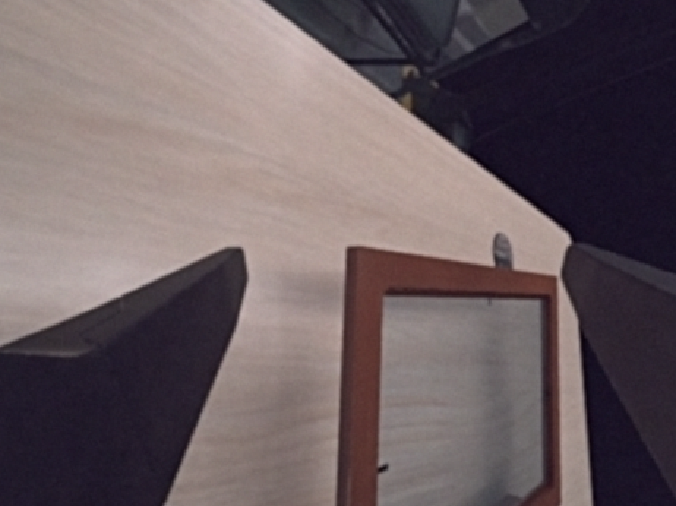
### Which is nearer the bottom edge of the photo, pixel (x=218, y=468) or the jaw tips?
Pixel (x=218, y=468).

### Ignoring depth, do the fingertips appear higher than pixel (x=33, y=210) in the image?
No.

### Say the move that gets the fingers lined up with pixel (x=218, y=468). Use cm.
Left: 7.8 cm, down: 11.9 cm.

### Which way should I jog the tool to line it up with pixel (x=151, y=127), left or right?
Left.

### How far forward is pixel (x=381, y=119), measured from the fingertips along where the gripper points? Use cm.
~22.7 cm.

